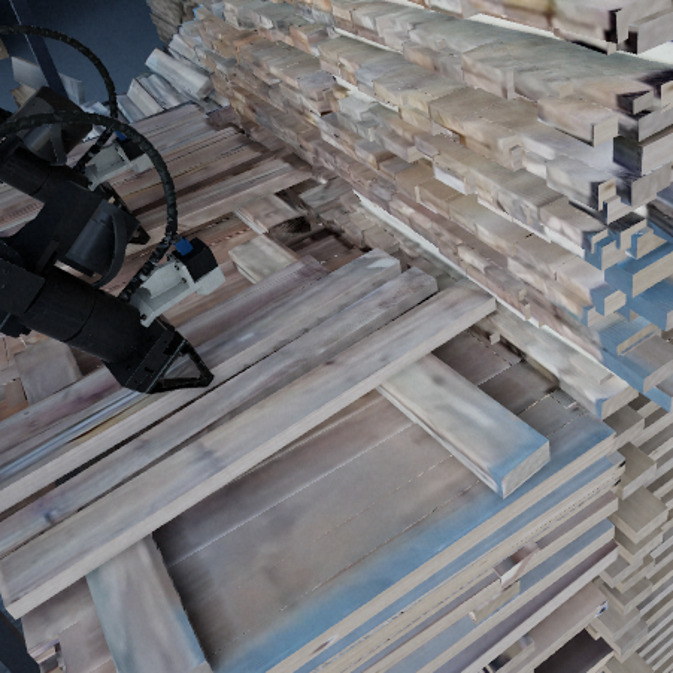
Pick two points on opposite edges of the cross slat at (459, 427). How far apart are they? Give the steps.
Actual span ≈ 6.4 cm
Endpoints: (444, 446), (487, 395)
Apparent span = √((487 - 444)² + (446 - 395)²) = 67 px
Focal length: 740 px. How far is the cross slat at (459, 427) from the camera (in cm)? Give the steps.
Distance from the camera = focal length × actual span / apparent span = 740 × 6.4 / 67 = 70.7 cm
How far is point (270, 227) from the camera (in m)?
1.019
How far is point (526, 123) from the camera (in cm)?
63.6
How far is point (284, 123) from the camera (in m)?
1.156
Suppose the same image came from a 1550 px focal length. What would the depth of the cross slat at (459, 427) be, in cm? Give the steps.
Distance from the camera = focal length × actual span / apparent span = 1550 × 6.4 / 67 = 148.1 cm
